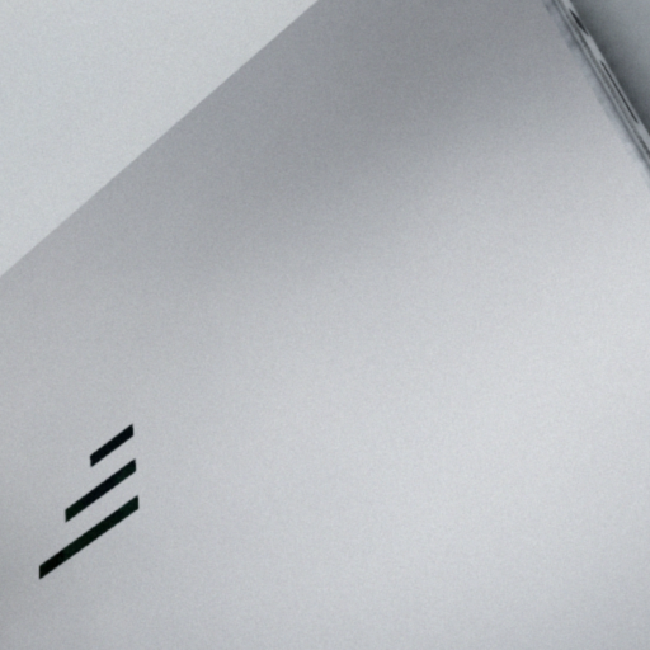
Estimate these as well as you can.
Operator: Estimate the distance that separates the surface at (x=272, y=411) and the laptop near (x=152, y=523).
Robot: 1.6 inches.
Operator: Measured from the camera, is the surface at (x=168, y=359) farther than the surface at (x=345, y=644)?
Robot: Yes.
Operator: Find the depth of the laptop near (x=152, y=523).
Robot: 11.5 inches.
